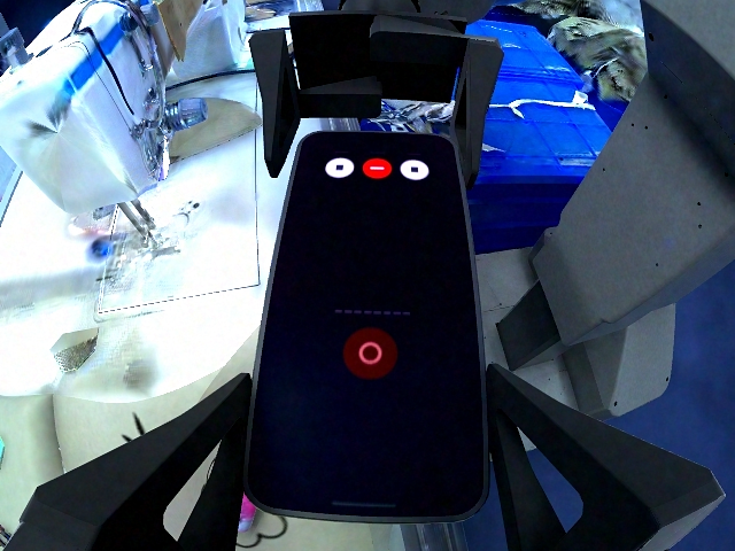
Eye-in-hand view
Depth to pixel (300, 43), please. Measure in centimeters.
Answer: Roughly 18.9 cm.
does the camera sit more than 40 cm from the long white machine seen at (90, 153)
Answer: No.
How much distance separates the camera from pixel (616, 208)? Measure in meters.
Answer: I'd say 0.368 m.
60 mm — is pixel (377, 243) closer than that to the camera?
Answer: No.
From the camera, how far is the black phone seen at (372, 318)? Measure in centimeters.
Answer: About 11.9 cm.
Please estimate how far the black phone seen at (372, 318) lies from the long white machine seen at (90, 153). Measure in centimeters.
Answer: approx 21.3 cm
